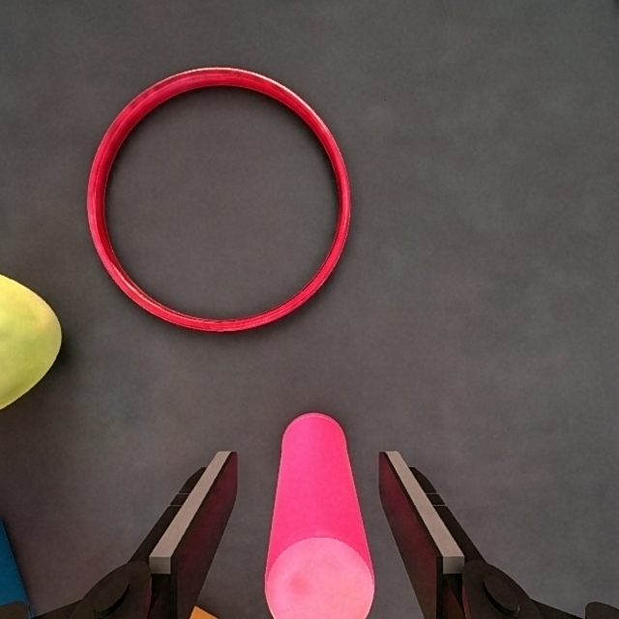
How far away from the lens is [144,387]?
0.103m

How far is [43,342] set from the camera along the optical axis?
0.081 meters

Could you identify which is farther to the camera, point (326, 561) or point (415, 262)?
point (415, 262)

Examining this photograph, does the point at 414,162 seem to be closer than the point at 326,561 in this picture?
No

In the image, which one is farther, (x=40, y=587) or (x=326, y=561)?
(x=40, y=587)

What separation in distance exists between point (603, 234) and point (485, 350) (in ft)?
0.286

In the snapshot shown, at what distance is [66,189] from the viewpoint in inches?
4.05

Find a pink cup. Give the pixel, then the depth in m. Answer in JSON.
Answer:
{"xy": [307, 532], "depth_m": 0.051}

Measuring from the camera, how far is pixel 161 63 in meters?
0.103

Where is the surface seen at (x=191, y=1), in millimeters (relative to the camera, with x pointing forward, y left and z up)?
(103, 61, 161)

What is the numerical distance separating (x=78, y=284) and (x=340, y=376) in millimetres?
145

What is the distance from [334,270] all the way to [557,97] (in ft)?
0.487

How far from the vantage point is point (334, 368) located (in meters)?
0.103

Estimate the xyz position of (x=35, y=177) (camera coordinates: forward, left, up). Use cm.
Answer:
(10.3, 14.3, 6.9)

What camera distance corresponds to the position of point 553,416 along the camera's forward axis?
0.104 metres

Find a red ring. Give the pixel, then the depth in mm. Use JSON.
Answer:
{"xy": [132, 117], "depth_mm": 99}

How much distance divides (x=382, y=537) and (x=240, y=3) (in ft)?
0.948

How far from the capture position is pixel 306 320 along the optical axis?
10.3cm

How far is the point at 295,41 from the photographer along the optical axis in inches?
4.07
